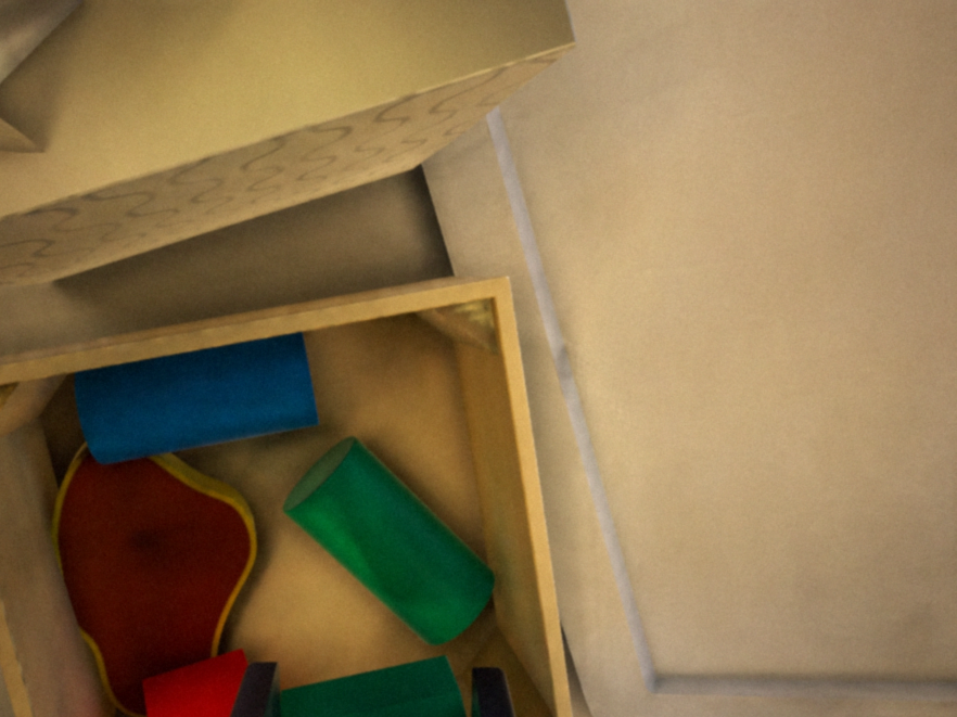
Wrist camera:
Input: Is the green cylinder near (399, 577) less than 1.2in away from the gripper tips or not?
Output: No
